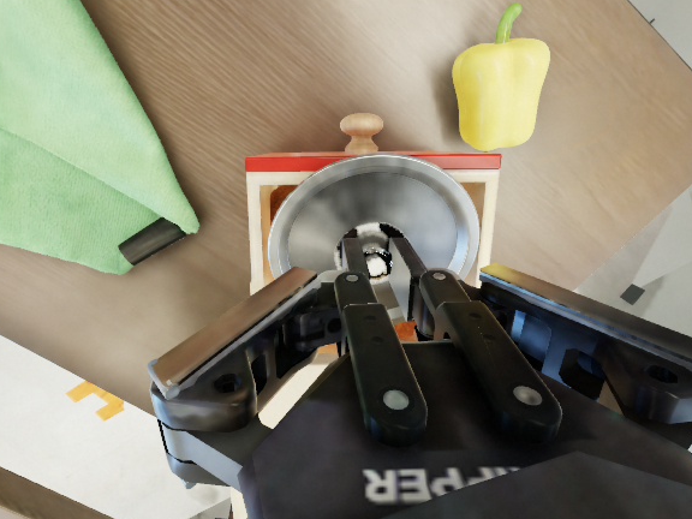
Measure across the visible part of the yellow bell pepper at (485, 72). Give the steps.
Physical size ≈ 4.9 cm
Edge pixels: (453, 65), (541, 86)
Apparent size = √((541 - 453)² + (86 - 65)²) = 90 px
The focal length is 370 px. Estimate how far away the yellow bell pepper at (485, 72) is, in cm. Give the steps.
Depth = focal length × physical size / apparent size = 370 × 4.9 / 90 = 20.1 cm
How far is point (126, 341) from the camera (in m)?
0.301
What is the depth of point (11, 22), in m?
0.205
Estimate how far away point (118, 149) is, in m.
0.242
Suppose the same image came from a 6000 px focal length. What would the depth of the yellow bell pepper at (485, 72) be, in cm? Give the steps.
Depth = focal length × physical size / apparent size = 6000 × 4.9 / 90 = 326.7 cm
